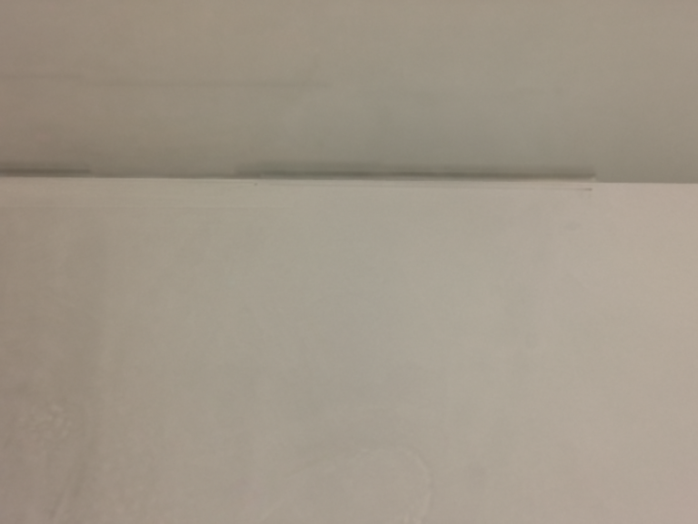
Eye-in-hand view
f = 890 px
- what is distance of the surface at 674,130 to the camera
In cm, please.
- 47.9 centimetres
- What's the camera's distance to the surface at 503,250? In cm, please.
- 44.8 centimetres
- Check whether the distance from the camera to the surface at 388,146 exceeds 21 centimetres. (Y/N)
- Y
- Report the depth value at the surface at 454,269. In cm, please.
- 43.8 centimetres
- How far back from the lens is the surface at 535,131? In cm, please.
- 48.4 centimetres
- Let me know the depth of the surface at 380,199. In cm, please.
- 48.5 centimetres
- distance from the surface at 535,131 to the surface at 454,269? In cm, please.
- 10.1 centimetres
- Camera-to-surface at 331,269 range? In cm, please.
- 44.1 centimetres
